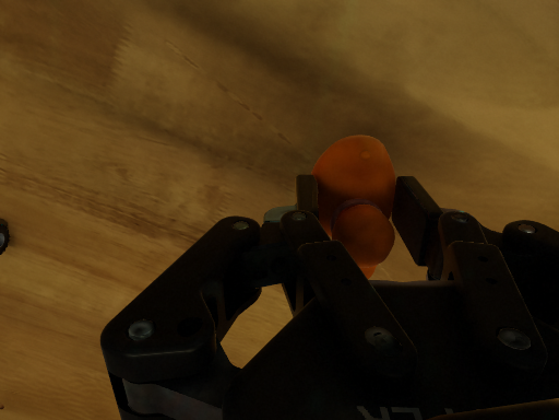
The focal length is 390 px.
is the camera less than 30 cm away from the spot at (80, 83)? yes
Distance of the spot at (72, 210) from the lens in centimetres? ~24.4 cm
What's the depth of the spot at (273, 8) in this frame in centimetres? ~18.9 cm
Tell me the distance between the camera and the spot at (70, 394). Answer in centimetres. ~32.8 cm
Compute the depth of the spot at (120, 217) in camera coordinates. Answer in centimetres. ~24.5 cm
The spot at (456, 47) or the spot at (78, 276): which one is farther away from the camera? the spot at (78, 276)
